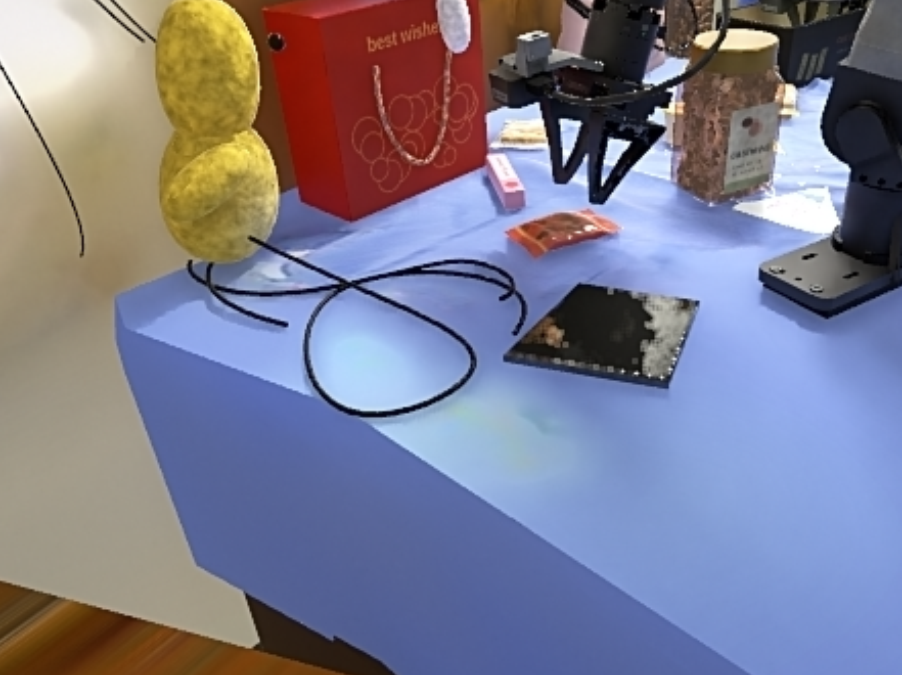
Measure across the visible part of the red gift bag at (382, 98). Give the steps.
Real span ≈ 21.0 cm
Edges: (284, 118), (484, 79)
Span in the image = sqrt((484 - 284)^2 + (118 - 79)^2) = 204 px
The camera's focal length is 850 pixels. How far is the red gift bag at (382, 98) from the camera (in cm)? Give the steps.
Depth = focal length * real span / span in the image = 850 * 21.0 / 204 = 87.5 cm
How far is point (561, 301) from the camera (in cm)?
65.8
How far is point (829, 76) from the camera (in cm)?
111.5
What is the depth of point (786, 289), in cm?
63.9
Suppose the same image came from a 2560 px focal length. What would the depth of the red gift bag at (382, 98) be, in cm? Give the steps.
Depth = focal length * real span / span in the image = 2560 * 21.0 / 204 = 263.5 cm
